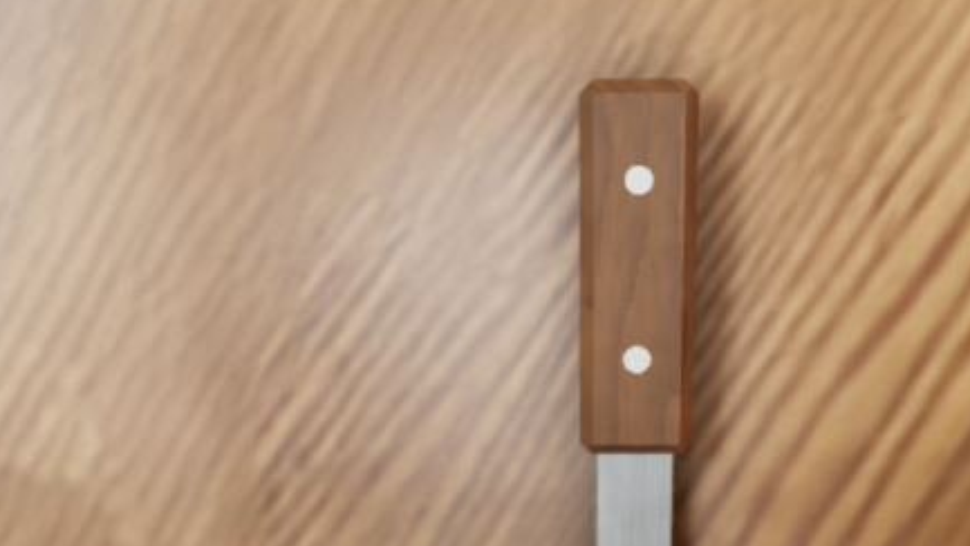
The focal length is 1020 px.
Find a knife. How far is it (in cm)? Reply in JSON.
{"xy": [637, 231], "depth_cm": 14.7}
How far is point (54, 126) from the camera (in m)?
0.158
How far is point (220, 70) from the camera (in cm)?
15.7
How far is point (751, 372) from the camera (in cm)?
16.3
